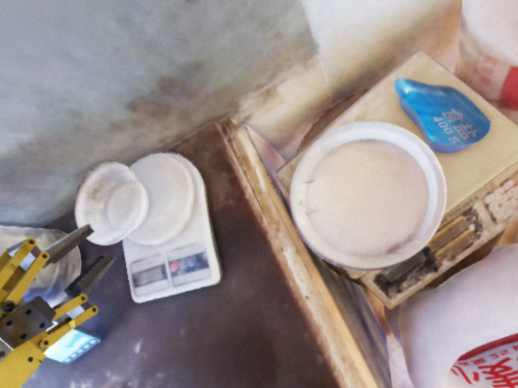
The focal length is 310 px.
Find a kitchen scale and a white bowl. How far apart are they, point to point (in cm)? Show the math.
Kitchen scale: pixel (189, 254), depth ≈ 45.6 cm
White bowl: pixel (369, 182), depth ≈ 43.3 cm
Gap across the image ≈ 28.0 cm
Depth gap = 45.6 − 43.3 = 2.3 cm
Total distance = √(gap across the image² + depth gap²) = √(28.0² + 2.3²) = 28.1 cm
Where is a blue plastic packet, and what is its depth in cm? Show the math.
Location: (449, 124)
Edges: (422, 82), (469, 147)
Span in pixels = √((469 − 422)² + (147 − 82)²) = 80 px
True span ≈ 11.0 cm
Depth = focal length × true span / span in pixels = 310 × 11.0 / 80 = 42.6 cm
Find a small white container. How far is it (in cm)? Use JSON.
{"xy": [112, 206], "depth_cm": 48.6}
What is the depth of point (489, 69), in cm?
49.5
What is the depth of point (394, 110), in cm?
48.9
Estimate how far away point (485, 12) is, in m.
0.454
